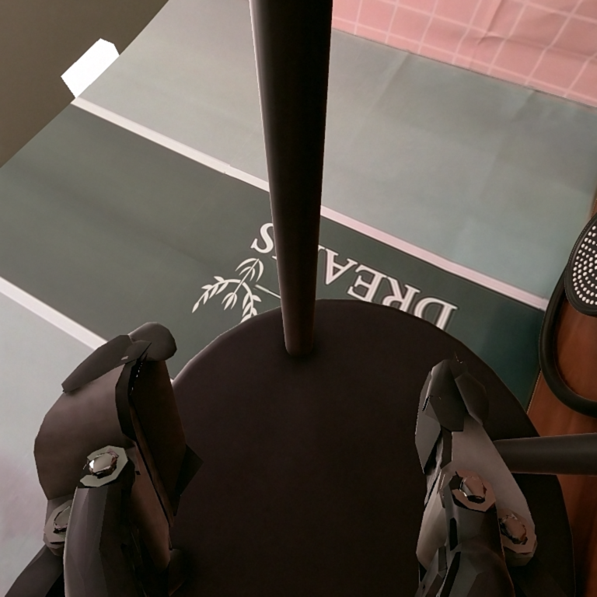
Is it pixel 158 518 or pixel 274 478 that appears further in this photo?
pixel 274 478

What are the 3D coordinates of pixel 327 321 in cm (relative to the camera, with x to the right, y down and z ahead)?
(2.4, 1.9, 29.8)

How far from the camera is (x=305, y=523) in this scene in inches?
9.61

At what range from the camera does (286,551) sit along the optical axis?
0.238 meters

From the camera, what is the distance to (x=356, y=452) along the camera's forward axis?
0.262m

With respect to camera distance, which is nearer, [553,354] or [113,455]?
[113,455]

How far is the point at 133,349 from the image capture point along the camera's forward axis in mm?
92

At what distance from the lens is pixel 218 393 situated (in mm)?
274

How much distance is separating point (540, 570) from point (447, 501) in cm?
2.3

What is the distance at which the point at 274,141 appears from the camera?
12.1 cm

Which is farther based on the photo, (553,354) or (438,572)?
(553,354)

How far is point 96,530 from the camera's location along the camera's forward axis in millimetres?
60

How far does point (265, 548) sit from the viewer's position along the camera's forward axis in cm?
23.8

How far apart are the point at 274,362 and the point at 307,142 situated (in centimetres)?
19.5

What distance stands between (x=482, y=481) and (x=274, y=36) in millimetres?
117

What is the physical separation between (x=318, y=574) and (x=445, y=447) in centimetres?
20.1

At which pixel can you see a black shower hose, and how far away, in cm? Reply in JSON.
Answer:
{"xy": [567, 397], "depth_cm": 32.6}

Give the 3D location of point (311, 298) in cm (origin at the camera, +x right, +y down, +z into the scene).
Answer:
(0.8, 0.0, 21.2)
